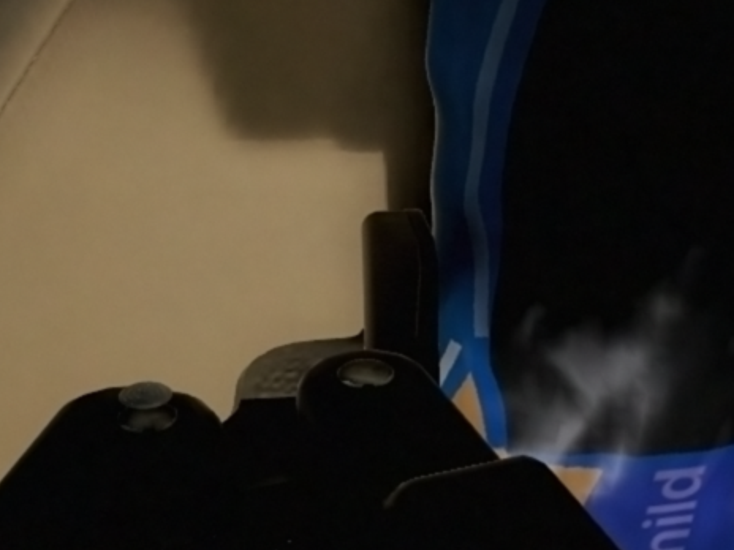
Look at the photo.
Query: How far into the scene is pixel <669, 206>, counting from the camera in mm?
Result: 162 mm
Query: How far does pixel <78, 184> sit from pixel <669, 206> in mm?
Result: 74 mm
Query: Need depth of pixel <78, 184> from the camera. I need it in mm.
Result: 184 mm
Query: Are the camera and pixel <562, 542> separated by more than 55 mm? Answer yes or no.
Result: yes
